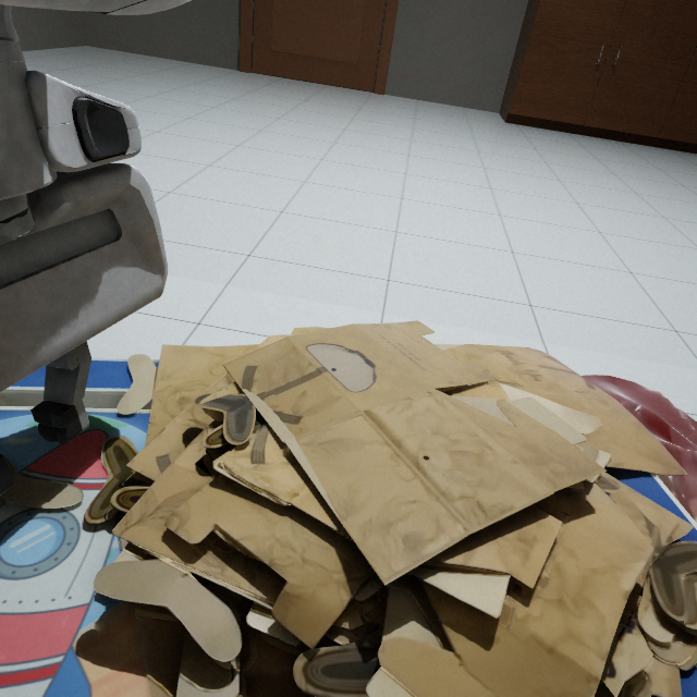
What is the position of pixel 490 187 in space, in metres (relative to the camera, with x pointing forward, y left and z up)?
(1.916, -0.503, 0.568)

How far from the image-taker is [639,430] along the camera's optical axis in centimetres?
37.0

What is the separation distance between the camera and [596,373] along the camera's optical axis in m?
0.94

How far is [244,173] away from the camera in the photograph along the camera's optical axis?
5.468 feet

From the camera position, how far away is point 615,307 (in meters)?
1.19

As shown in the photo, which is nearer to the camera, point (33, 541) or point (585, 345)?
point (33, 541)

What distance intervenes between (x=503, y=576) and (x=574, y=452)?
85mm

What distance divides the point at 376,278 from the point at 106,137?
3.089ft

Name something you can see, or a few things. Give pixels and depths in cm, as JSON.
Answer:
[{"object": "flat cardboard cutout", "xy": [147, 577], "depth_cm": 20.9}, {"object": "flattened brown cardboard", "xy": [454, 485], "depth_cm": 22.7}]

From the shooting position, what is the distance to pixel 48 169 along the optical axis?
196 mm

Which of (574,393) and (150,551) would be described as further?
(574,393)

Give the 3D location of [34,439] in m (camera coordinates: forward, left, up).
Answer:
(0.293, 0.170, -0.049)

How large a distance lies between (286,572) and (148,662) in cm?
6.3

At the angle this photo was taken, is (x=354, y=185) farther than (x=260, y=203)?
Yes

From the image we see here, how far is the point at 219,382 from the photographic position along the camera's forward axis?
1.073 ft

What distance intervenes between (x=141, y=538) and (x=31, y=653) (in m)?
0.05

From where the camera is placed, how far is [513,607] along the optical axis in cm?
20.0

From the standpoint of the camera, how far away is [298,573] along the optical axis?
0.20 meters
